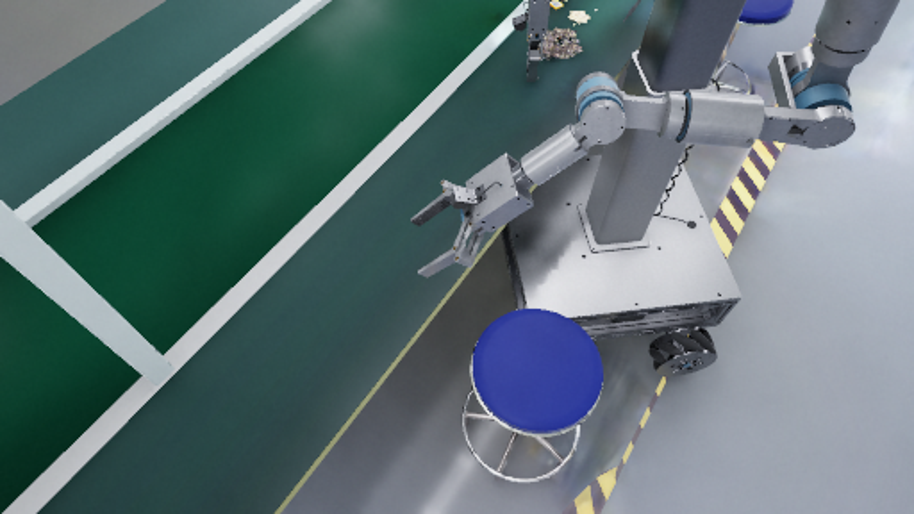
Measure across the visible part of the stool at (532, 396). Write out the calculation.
Actual size ≈ 26.3 cm
Edge pixels: (473, 387), (594, 407)
Apparent size = sqrt((594 - 473)^2 + (407 - 387)^2) = 123 px
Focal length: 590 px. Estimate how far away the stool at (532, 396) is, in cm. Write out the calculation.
Depth = focal length * actual size / apparent size = 590 * 26.3 / 123 = 126.2 cm
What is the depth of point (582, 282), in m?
1.61
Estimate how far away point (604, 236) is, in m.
1.63
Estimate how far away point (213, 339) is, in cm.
103.4
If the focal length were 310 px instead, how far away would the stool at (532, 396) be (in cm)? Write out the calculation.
Depth = focal length * actual size / apparent size = 310 * 26.3 / 123 = 66.3 cm
